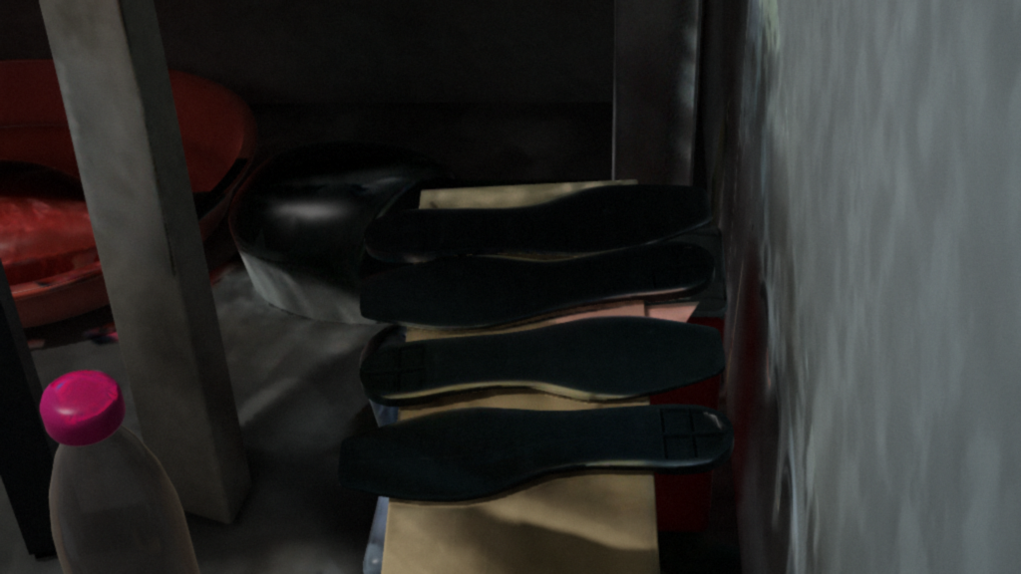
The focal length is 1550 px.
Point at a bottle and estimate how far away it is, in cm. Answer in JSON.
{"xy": [107, 487], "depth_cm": 96.8}
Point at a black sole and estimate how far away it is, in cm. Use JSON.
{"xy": [414, 458], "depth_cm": 96.0}
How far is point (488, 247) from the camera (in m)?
1.104
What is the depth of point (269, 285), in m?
1.475
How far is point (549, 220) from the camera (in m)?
1.127
